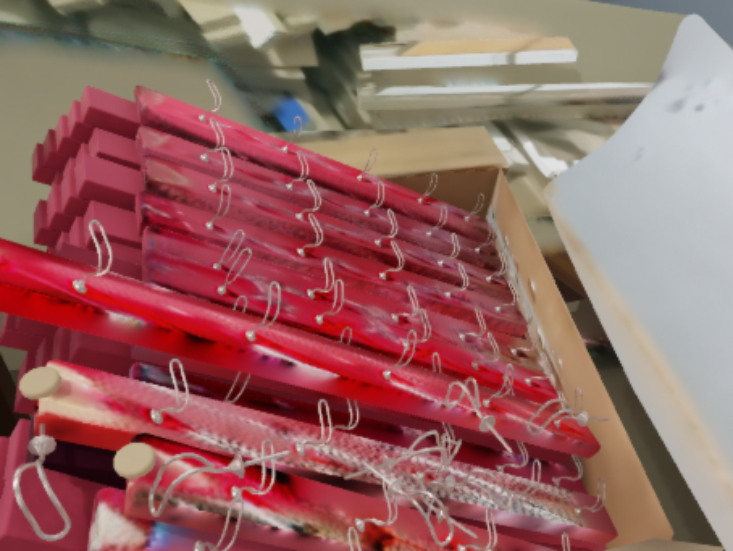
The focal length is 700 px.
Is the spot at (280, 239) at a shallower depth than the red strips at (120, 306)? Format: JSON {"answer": false}
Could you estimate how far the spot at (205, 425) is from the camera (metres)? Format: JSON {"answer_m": 0.415}
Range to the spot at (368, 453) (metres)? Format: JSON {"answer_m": 0.483}
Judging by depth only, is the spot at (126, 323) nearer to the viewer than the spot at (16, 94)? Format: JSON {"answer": true}
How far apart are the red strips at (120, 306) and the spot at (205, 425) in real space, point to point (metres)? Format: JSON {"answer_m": 0.085}
